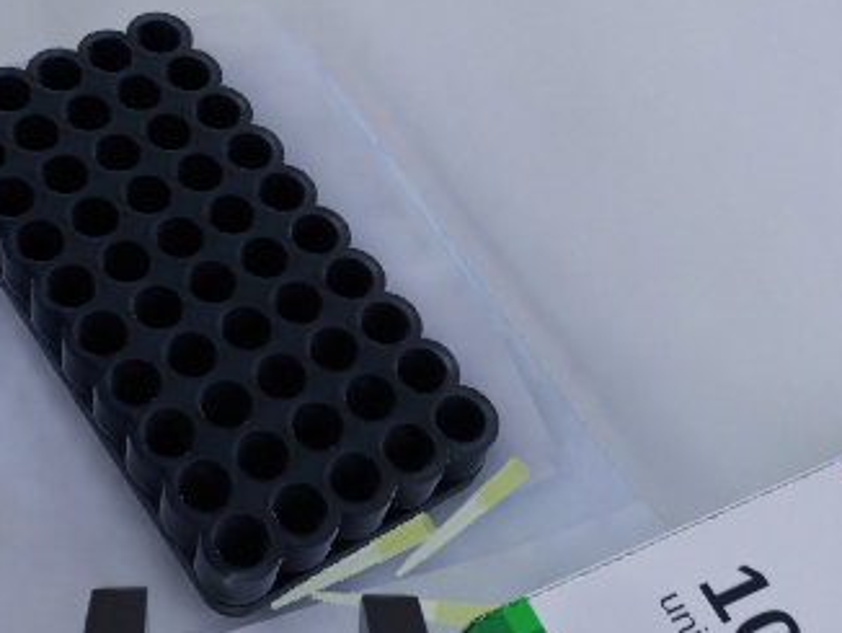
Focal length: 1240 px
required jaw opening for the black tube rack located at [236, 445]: 95 mm
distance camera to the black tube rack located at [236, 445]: 329 mm
